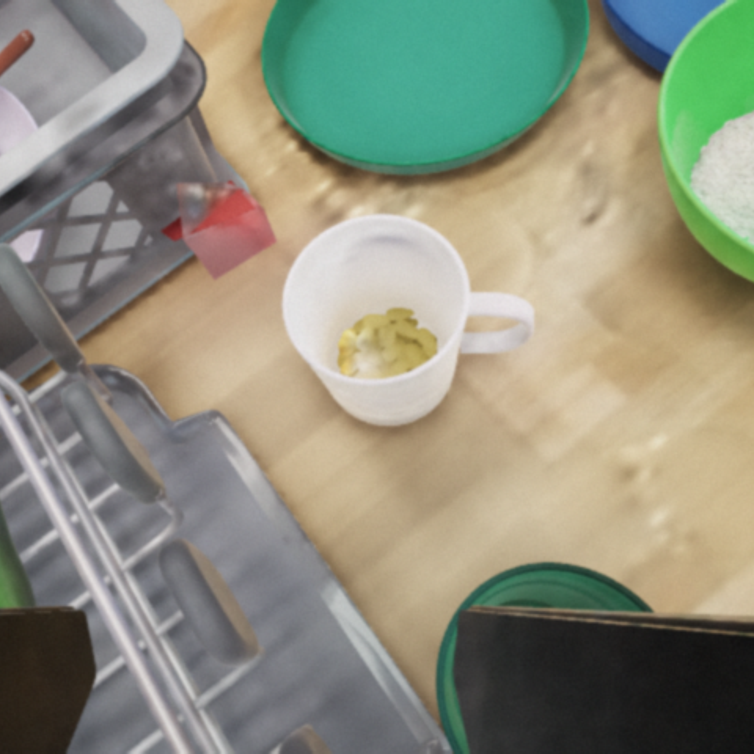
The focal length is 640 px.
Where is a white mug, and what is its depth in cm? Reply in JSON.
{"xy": [406, 275], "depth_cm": 29.2}
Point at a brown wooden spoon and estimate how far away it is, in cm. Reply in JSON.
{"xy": [16, 51], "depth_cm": 38.4}
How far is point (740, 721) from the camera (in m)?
0.029
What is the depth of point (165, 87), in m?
0.277
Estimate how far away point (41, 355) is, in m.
0.350
